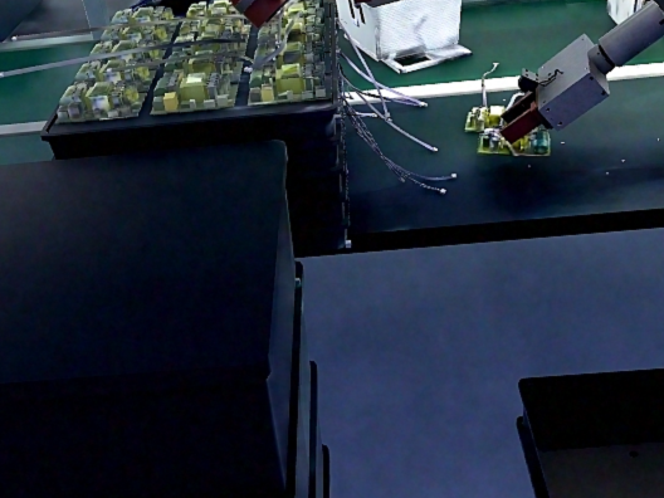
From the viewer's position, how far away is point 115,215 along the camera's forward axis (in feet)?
2.831

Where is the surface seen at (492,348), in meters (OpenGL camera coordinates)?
(0.389, -0.243, -1.953)

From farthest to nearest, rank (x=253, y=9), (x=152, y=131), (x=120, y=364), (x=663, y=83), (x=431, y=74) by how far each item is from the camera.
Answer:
(x=431, y=74) > (x=663, y=83) > (x=253, y=9) > (x=152, y=131) > (x=120, y=364)

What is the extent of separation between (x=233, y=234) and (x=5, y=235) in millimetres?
250

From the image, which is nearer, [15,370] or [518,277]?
[15,370]

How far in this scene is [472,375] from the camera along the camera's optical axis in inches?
74.21

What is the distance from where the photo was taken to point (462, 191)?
1182mm

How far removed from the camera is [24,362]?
67.5 centimetres

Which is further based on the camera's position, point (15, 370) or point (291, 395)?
point (291, 395)

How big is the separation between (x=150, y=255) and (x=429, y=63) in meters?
0.943

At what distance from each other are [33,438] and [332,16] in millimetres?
798

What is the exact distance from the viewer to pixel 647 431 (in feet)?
4.004

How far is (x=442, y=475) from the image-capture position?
1652 millimetres

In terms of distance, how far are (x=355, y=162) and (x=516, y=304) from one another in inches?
37.47

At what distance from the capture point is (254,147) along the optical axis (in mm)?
965

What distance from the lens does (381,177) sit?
123.8 cm

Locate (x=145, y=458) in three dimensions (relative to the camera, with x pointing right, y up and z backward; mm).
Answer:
(-168, -188, -719)
